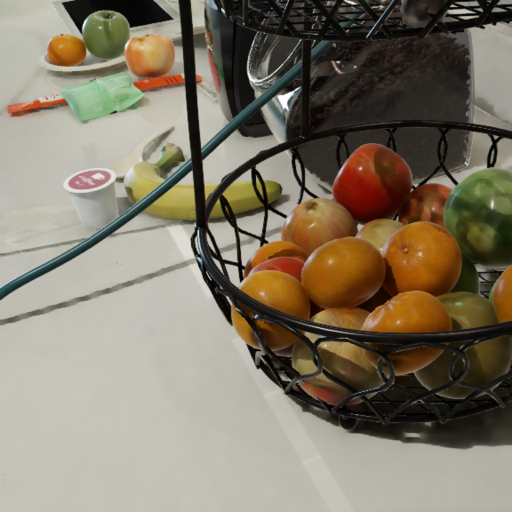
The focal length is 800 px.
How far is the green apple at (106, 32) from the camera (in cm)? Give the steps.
Physical size ≈ 7.3 cm
Opposite edges: (106, 10), (106, 60)
Apparent size = 60 − 10 = 50 px
Depth = focal length × physical size ÷ apparent size = 800 × 7.3 ÷ 50 = 116.8 cm
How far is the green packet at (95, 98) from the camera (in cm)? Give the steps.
Physical size ≈ 8.8 cm
Opposite edges: (70, 106), (134, 87)
Apparent size = √((134 − 70)² + (106 − 87)²) = 67 px
Depth = focal length × physical size ÷ apparent size = 800 × 8.8 ÷ 67 = 105.1 cm
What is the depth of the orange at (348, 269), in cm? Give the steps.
Physical size ≈ 5.3 cm
Opposite edges: (306, 291), (381, 254)
Apparent size = √((381 − 306)² + (291 − 254)²) = 84 px
Depth = focal length × physical size ÷ apparent size = 800 × 5.3 ÷ 84 = 50.5 cm
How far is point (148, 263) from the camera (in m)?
0.727
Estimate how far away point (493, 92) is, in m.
0.929
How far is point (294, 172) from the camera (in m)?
0.687
